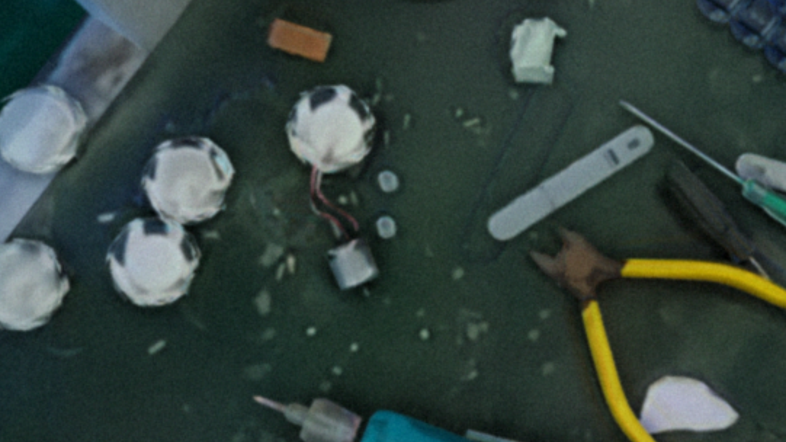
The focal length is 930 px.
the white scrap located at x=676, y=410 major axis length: 0.042 m
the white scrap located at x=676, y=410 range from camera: 0.451 m
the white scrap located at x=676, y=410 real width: 0.025 m
